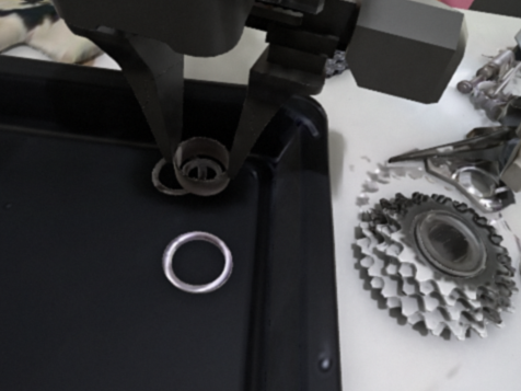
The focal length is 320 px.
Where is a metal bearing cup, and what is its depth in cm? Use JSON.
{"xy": [221, 180], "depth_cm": 18.2}
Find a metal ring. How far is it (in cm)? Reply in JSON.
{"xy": [210, 287], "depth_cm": 16.7}
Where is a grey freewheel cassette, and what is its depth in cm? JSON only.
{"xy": [429, 248], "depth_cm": 17.1}
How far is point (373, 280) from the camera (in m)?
0.180
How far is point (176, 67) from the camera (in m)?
0.167
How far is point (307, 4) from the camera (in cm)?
7.1
